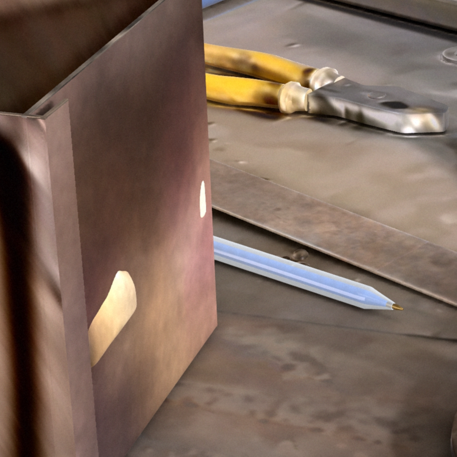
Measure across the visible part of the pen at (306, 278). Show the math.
Real size ≈ 1.0 cm
Edges: (303, 288), (310, 266)
Size in the image = √((310 - 303)² + (288 - 266)²) = 23 px
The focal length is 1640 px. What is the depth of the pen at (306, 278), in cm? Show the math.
Depth = focal length · real size / size in the image = 1640 · 1.0 / 23 = 71.3 cm
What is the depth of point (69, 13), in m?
0.65
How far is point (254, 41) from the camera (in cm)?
101.7
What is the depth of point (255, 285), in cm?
72.5
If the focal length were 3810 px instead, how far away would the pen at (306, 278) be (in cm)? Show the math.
Depth = focal length · real size / size in the image = 3810 · 1.0 / 23 = 165.7 cm
